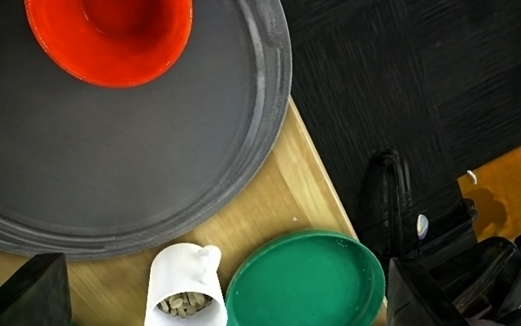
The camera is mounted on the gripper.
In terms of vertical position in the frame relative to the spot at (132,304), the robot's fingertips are further up.
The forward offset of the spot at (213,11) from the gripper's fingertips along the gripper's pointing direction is 27.2 cm.
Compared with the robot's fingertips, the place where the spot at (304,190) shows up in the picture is higher.
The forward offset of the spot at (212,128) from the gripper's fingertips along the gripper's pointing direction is 29.0 cm.
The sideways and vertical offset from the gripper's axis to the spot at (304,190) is 5.4 cm right and 7.7 cm down.
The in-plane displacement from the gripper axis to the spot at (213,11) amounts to 3.1 cm left and 9.5 cm up.
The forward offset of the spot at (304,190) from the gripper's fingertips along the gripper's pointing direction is 32.4 cm.
